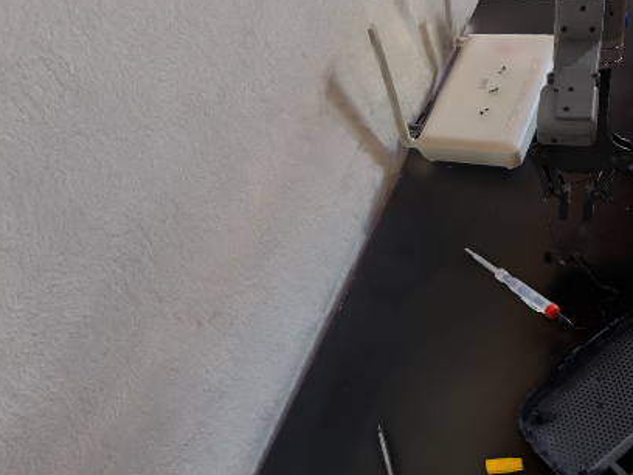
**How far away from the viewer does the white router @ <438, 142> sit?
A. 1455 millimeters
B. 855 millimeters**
B. 855 millimeters

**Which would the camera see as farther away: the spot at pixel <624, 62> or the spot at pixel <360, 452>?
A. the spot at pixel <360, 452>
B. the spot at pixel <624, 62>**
B. the spot at pixel <624, 62>

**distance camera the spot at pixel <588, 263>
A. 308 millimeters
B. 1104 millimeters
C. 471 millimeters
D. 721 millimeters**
D. 721 millimeters

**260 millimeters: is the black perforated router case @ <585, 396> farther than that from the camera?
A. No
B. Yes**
B. Yes

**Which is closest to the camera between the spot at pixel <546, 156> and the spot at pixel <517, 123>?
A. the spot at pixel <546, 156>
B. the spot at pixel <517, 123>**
A. the spot at pixel <546, 156>

